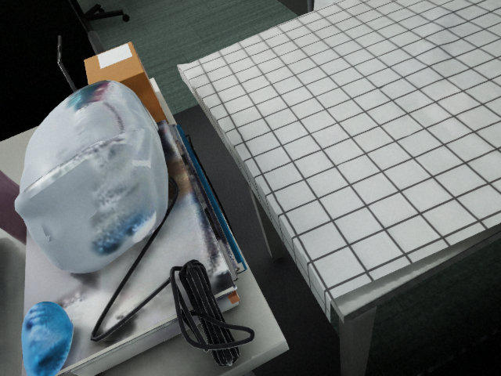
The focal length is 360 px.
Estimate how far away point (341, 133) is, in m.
0.543
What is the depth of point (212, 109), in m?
0.645
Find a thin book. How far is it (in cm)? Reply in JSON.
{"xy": [184, 149], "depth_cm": 50.2}
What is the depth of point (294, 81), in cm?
65.1
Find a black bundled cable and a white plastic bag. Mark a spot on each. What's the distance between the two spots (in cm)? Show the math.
Black bundled cable: pixel (222, 348), depth ≈ 31.4 cm
White plastic bag: pixel (98, 212), depth ≈ 33.4 cm
Gap in the image plane ≈ 16.5 cm
Depth gap = 33.4 - 31.4 = 2.0 cm
Straight-line distance = √(gap in the image plane² + depth gap²) = √(16.5² + 2.0²) = 16.6 cm
